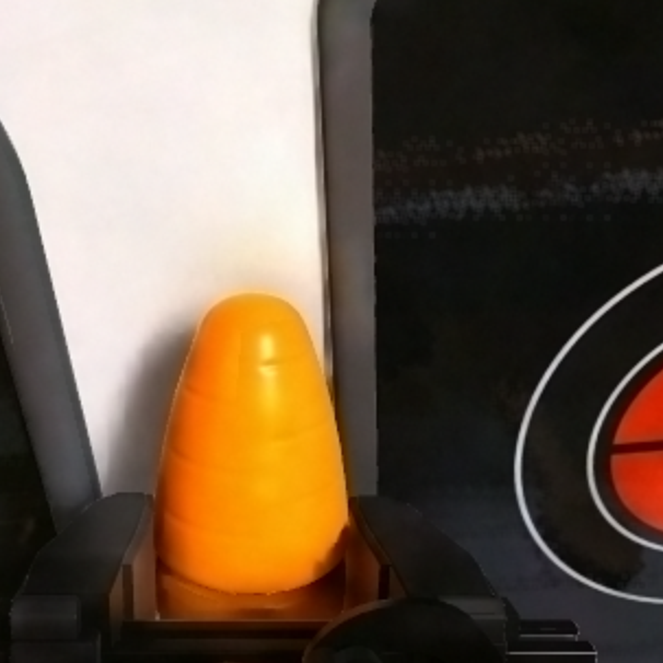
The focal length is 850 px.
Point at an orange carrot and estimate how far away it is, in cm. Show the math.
Pixel: (237, 432)
Edges: (251, 293), (251, 594)
Size in pixels = 594 - 293 = 301 px
Physical size ~ 5.0 cm
Distance from the camera = focal length * physical size / size in pixels = 850 * 5.0 / 301 = 14.1 cm
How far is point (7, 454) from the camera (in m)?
0.258
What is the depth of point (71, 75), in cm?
14.4
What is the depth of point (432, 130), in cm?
14.5
